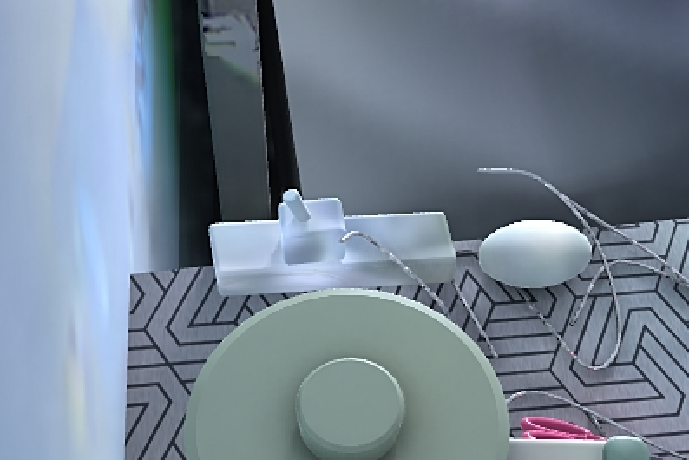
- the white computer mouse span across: 4.8cm.
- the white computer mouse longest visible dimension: 7.7cm.
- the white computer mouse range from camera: 86.9cm.
